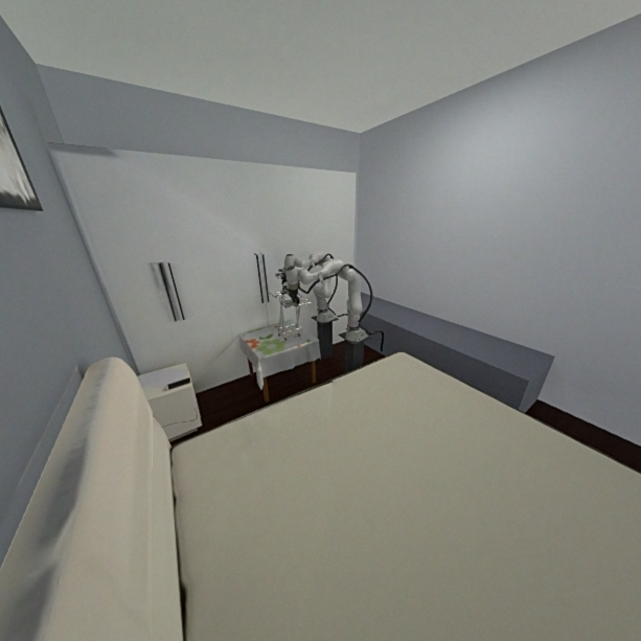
Operator: Give me the depth of the white wardrobe at (156, 225).
Robot: about 1.81 metres
Operator: Where along the depth axis is the spot at (254, 181), counting from the camera?
Robot: about 2.09 metres
Operator: Okay, the spot at (335, 341) versus the spot at (228, 181): which one's closer to the camera?
Robot: the spot at (228, 181)
Operator: How far back from the lens is the silver metal folding stool at (274, 294)?
Robot: about 2.21 metres
Operator: dist the spot at (159, 239) to the silver metal folding stool at (274, 294)?
Robot: about 0.99 metres
Operator: Check whether the spot at (272, 243) lies at a greater depth than the spot at (142, 274). Yes or no?
Robot: yes
